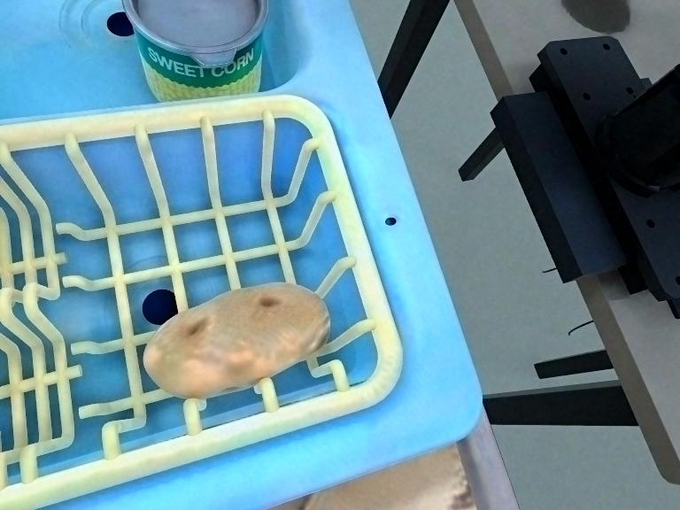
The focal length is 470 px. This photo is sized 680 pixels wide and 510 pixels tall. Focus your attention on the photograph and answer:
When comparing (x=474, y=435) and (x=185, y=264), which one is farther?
(x=474, y=435)

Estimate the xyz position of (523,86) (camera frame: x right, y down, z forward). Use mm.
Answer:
(151, -138, 384)

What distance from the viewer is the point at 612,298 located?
0.33 meters

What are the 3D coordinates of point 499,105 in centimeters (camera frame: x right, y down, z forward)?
(11.9, -11.1, 34.8)

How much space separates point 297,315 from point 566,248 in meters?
0.22

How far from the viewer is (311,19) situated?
22.1 centimetres

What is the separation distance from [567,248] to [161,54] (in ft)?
0.88

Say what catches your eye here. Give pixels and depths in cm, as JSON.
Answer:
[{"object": "brown potato", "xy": [279, 338], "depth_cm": 16.5}, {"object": "yellow dish rack", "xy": [159, 121], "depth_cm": 18.1}]

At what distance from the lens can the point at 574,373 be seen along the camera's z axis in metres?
0.97

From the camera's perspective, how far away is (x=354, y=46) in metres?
0.22

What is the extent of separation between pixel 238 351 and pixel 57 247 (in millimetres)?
116

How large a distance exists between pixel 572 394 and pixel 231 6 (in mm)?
463

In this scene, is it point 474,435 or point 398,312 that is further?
point 474,435

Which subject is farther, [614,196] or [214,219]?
[614,196]

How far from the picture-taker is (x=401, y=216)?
19.6cm

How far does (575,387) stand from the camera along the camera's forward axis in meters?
0.49

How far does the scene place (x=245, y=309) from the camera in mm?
172

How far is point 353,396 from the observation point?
0.16 metres
